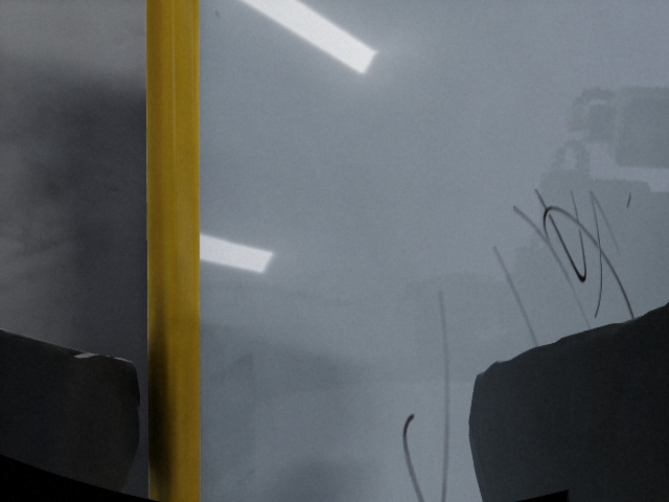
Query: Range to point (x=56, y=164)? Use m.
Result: 0.177 metres
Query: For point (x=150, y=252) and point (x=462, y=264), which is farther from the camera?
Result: point (x=462, y=264)
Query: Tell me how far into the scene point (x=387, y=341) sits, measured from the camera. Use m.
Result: 0.149 metres
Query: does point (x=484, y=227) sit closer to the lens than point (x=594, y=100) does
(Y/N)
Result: Y
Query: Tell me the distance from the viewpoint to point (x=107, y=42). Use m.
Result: 0.205 metres
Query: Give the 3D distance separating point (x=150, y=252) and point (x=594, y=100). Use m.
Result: 0.148 metres
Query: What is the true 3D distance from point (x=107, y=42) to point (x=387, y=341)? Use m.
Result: 0.113 metres
